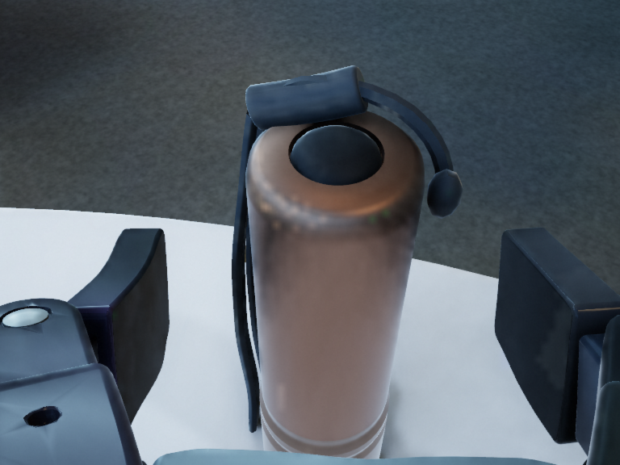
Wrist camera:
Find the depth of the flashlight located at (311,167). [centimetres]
9.0 centimetres

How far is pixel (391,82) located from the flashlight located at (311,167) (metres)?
1.434 metres

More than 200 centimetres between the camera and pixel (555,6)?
nope

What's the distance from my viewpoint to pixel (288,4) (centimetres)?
168.6 centimetres

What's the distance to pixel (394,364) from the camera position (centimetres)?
17.7 centimetres

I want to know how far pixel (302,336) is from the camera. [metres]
0.105 metres

